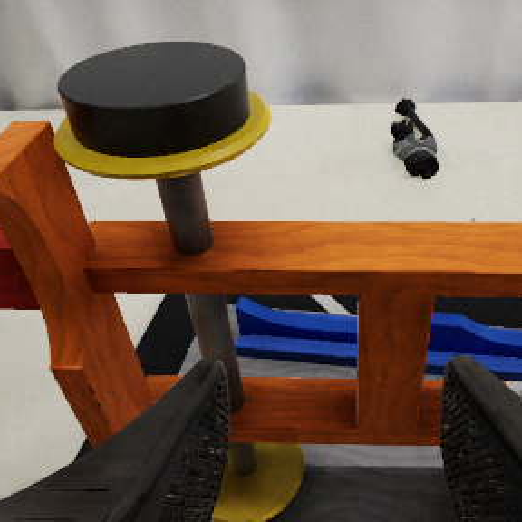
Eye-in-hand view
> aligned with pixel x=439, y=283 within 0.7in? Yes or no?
no
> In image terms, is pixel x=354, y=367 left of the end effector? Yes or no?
no
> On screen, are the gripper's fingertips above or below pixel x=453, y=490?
above
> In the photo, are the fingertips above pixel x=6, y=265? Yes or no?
no
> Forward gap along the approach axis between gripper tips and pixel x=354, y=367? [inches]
4.5in
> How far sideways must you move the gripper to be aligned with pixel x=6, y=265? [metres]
left by 0.077m
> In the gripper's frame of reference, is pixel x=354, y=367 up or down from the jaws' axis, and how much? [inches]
down by 2.4in
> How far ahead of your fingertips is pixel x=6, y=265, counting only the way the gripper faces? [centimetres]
1.7cm
